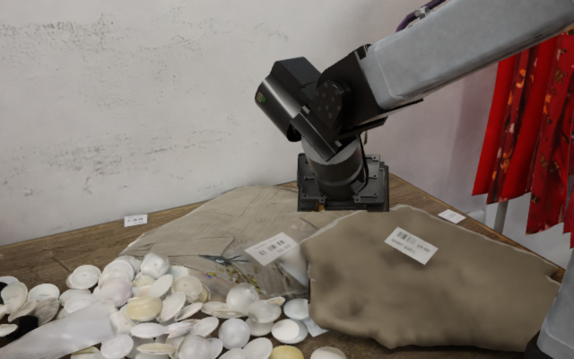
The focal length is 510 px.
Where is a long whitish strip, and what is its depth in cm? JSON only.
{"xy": [62, 335], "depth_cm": 56.5}
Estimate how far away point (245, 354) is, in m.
0.57
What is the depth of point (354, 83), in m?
0.43
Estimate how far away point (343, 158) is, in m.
0.49
